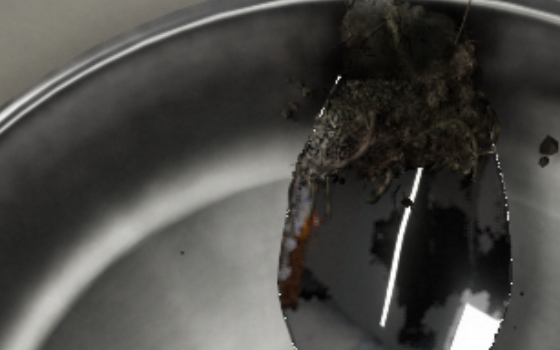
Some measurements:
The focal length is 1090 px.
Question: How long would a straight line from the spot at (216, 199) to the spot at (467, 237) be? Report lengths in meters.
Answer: 0.044 m

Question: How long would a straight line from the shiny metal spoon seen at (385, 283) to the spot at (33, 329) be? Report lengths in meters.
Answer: 0.063 m

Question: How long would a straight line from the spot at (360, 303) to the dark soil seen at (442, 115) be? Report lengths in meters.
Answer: 0.037 m

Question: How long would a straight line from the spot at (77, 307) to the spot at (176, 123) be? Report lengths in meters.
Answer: 0.038 m

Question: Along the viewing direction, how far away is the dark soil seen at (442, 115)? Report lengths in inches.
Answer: 7.1 in

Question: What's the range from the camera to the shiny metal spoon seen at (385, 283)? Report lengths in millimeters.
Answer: 193 mm

